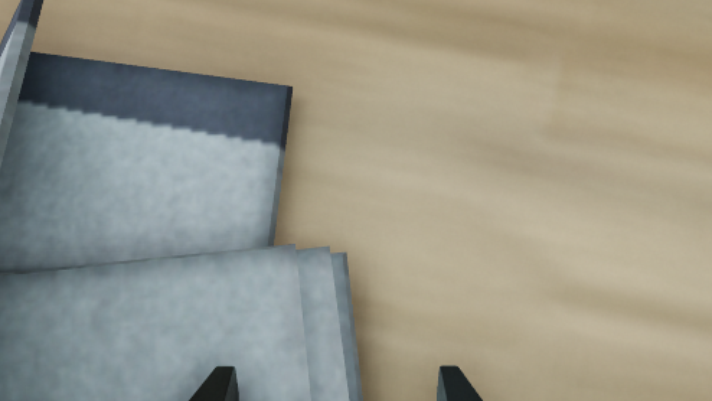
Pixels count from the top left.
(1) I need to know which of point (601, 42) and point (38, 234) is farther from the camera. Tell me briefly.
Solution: That's point (601, 42).
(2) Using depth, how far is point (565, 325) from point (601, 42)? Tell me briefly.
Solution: My estimate is 80 mm.
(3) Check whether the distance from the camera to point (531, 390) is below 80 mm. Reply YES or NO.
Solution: NO
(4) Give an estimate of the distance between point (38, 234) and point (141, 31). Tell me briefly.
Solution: Roughly 62 mm in a straight line.
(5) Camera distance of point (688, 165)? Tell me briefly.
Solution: Somewhere near 171 mm.
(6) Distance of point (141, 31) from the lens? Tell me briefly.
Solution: Somewhere near 180 mm.
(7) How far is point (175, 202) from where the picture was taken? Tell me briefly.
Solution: Roughly 160 mm.
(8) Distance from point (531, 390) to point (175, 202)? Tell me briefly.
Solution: Looks like 96 mm.
